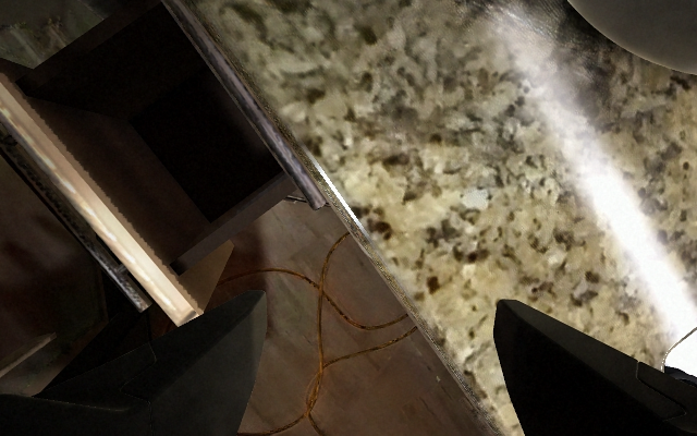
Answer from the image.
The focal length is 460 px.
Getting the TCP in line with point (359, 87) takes 0.005 metres to the left and 0.049 metres up.
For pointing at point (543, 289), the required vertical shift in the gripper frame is down.
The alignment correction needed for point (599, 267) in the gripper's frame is 0.115 metres to the right and 0.038 metres down.
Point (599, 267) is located 0.168 metres from the end effector's fingertips.
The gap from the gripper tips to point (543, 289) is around 0.146 metres.
